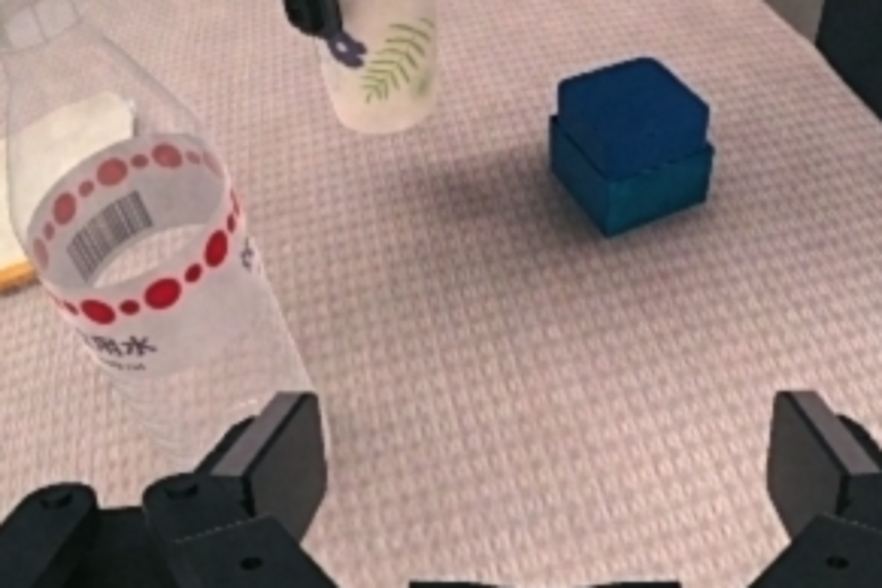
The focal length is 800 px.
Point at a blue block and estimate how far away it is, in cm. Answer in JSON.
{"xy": [634, 180], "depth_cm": 37.6}
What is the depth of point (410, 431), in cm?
32.9
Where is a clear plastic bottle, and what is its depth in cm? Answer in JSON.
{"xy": [134, 280], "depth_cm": 19.0}
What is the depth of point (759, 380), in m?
0.342
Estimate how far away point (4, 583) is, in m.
0.076
